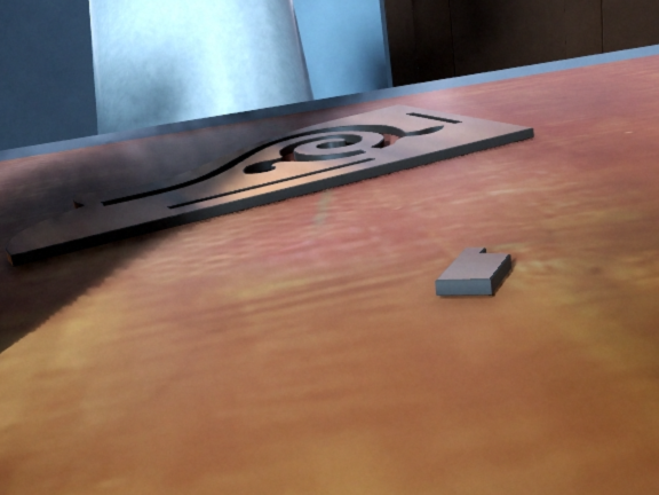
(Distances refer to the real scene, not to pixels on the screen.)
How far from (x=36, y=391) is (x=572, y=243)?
0.344 feet

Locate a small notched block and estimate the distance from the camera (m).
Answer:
(485,274), 0.145 m

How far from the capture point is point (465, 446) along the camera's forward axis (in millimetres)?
102

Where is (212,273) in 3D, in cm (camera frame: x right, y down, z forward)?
(-2.5, 0.6, 17.5)

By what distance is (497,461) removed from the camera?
0.098 meters

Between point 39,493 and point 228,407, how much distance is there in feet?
0.093

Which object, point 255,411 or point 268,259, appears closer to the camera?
point 255,411

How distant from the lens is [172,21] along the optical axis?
572mm

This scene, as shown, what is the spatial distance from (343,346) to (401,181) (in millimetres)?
101

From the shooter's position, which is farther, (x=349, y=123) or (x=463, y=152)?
(x=349, y=123)

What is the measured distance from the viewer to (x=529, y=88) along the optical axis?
1.115 ft

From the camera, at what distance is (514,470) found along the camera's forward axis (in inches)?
3.79

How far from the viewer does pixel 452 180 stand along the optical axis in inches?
8.69

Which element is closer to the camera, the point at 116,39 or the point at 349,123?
the point at 349,123

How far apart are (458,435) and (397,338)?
3.1cm

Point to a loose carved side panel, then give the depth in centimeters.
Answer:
(232, 193), 22.7 centimeters

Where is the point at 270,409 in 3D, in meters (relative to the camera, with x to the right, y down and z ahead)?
(-0.008, 0.023, 0.116)

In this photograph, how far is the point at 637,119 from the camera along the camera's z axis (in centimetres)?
26.0

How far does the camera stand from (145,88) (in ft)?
1.839
